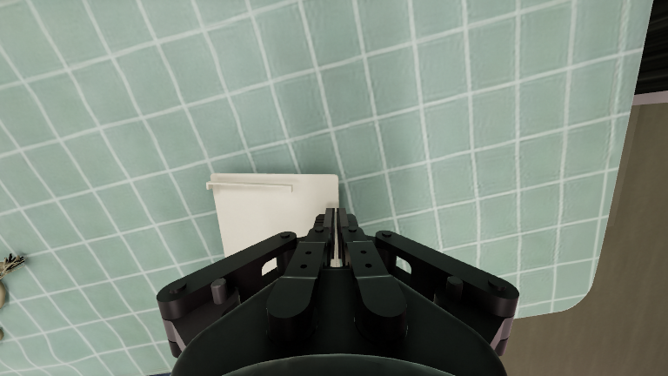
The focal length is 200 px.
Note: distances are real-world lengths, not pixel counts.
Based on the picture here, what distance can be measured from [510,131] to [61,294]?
489 mm

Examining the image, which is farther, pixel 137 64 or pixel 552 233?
pixel 552 233

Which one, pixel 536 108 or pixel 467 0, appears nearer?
pixel 467 0

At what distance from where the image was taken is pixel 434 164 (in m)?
0.18

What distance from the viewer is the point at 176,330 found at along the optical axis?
6.4 cm

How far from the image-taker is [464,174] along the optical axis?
184 mm

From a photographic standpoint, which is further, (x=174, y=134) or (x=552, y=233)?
(x=552, y=233)

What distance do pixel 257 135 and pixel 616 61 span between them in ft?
0.97

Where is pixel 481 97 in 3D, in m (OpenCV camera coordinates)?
(0.123, -0.076, 0.165)

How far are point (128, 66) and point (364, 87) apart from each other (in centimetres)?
19.1

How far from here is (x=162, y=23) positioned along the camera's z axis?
0.497 feet

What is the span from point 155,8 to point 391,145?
0.692 ft

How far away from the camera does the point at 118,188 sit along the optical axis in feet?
0.62

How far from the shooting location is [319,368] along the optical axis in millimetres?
23

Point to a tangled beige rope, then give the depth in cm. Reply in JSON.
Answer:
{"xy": [10, 265], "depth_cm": 19.7}

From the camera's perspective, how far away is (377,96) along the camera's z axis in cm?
16.5

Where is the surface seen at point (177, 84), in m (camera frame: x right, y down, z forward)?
(-0.128, -0.085, 0.163)

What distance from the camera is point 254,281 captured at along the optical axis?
0.290 feet
